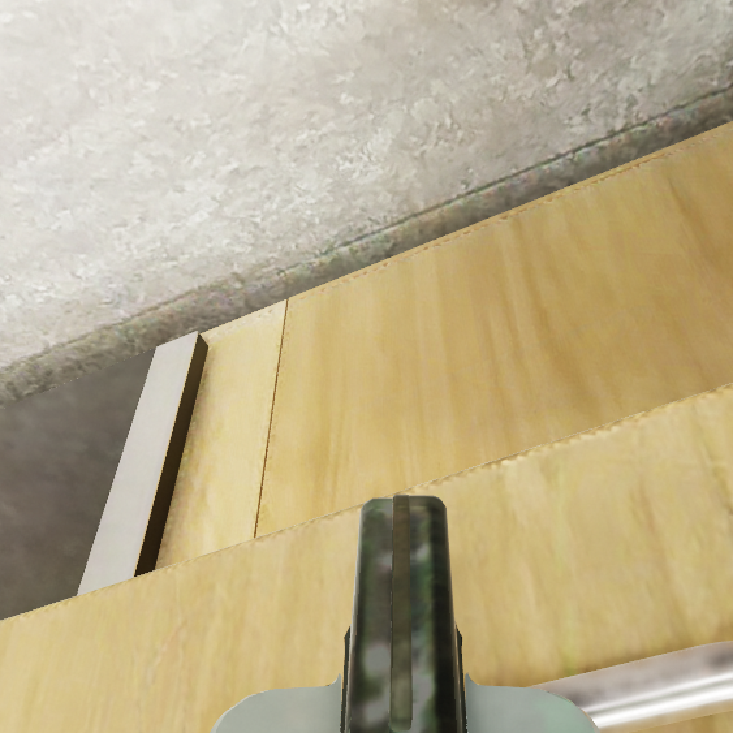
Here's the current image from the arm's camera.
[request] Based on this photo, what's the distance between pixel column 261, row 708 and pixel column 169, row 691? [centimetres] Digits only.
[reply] 9.7
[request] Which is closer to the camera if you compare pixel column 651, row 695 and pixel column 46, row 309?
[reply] pixel column 651, row 695
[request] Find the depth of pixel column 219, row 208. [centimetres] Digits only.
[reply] 88.7
